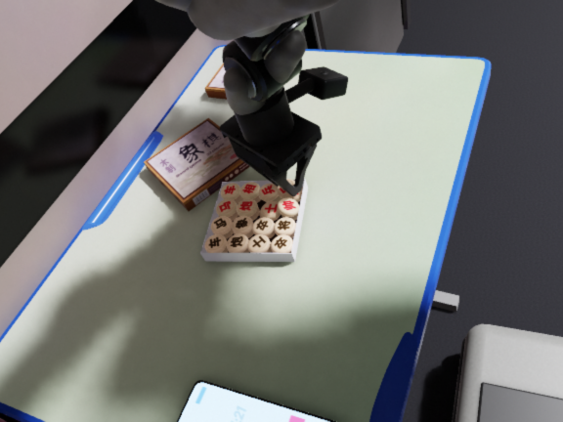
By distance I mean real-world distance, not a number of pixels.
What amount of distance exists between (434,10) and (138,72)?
1.674 metres

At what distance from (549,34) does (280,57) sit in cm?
178.3

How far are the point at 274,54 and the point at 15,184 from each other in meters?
0.378

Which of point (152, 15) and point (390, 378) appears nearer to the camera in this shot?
point (390, 378)

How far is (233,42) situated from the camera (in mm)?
448

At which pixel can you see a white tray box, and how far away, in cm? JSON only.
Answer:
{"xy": [289, 258], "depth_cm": 58.6}

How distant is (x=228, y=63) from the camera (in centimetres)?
45.6

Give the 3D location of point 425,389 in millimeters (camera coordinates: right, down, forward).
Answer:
(330, 408, 1164)

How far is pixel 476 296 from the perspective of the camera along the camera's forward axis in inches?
50.07

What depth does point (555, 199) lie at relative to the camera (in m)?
1.389

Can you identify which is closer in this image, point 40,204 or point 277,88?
point 277,88

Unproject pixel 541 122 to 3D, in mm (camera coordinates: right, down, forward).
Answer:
(810, -276, 1573)

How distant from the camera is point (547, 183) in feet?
4.687

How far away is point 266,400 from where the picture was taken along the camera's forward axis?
0.489 metres

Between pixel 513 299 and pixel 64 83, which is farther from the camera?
pixel 513 299

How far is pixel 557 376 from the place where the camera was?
36.90 inches

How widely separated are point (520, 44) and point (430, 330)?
117.5 centimetres

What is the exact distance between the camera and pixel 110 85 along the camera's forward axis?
28.41 inches
